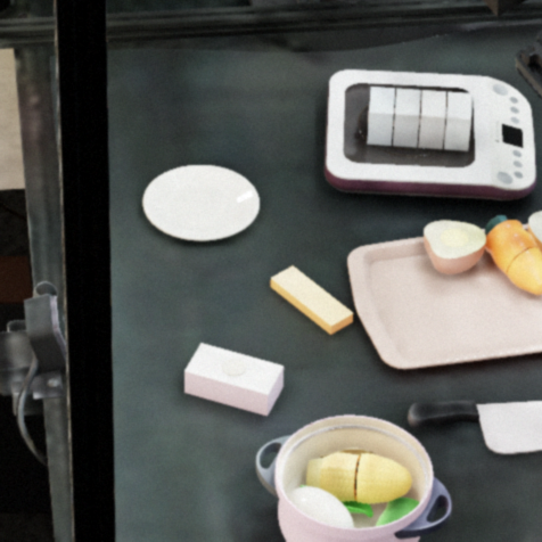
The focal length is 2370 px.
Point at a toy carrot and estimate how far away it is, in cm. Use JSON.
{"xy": [523, 267], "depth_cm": 193.9}
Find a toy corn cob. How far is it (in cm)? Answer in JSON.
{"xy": [384, 475], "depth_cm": 174.2}
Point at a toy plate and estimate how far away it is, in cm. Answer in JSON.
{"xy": [208, 214], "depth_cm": 201.0}
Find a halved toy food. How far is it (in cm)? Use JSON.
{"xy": [453, 240], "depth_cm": 195.4}
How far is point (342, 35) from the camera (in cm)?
222.1
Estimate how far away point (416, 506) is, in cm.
174.9
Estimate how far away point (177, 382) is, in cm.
186.1
